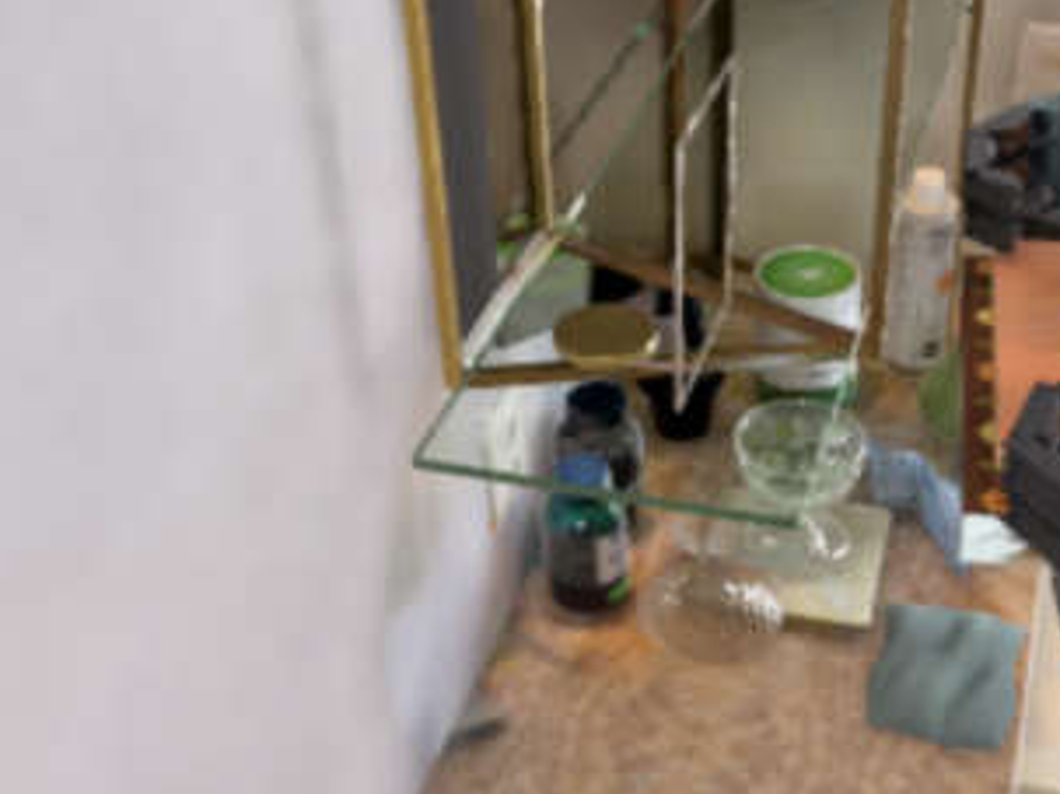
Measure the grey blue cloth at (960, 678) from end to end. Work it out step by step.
Physical size ≈ 10.8 cm
Edge pixels: (874, 667), (1013, 685)
Size in the image = √((1013 − 874)² + (685 − 667)²) = 140 px
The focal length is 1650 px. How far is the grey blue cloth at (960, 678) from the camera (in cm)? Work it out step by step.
Depth = focal length × physical size / size in the image = 1650 × 10.8 / 140 = 127.3 cm
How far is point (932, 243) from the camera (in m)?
1.567
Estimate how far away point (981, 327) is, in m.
0.984
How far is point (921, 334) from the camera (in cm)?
162.8
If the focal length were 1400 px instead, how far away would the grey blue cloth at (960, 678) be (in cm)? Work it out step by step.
Depth = focal length × physical size / size in the image = 1400 × 10.8 / 140 = 108.0 cm
